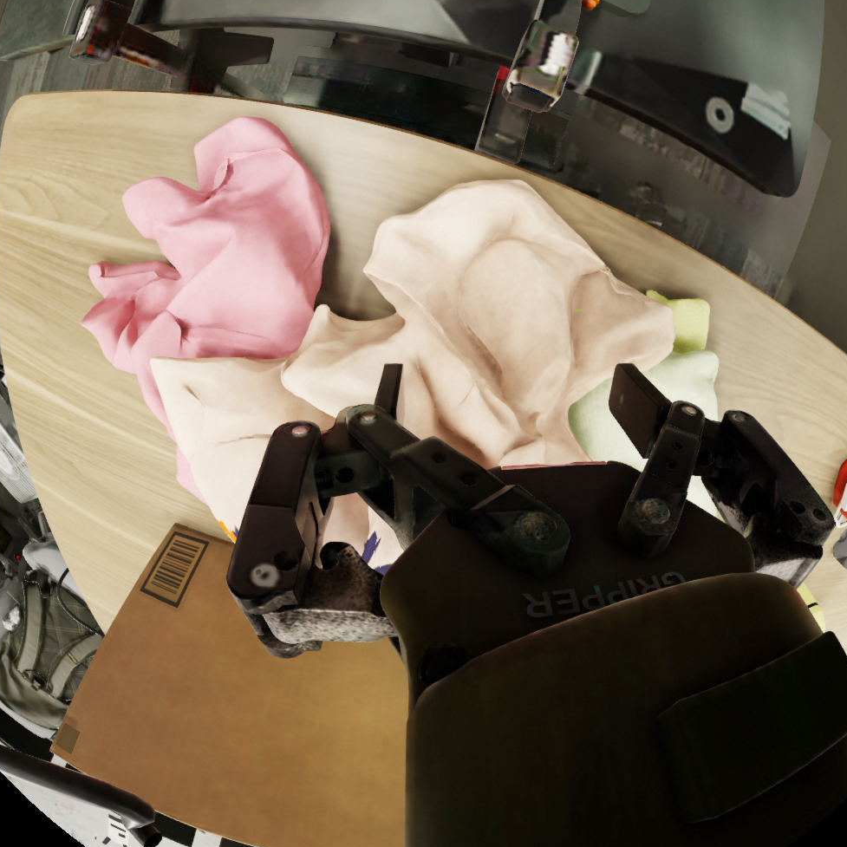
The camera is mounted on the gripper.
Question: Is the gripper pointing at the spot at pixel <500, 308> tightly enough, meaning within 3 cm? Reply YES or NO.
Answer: YES

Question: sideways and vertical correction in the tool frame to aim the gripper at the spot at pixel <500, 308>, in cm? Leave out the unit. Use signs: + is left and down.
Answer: -0.5, -1.1

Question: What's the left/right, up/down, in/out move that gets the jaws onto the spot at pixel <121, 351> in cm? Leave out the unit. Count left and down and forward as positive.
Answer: +20.9, -0.2, +2.2

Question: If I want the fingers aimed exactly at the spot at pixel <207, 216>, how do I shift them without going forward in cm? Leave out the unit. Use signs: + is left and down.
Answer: +14.2, -6.8

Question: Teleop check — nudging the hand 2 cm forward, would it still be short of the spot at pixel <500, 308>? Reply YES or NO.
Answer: YES

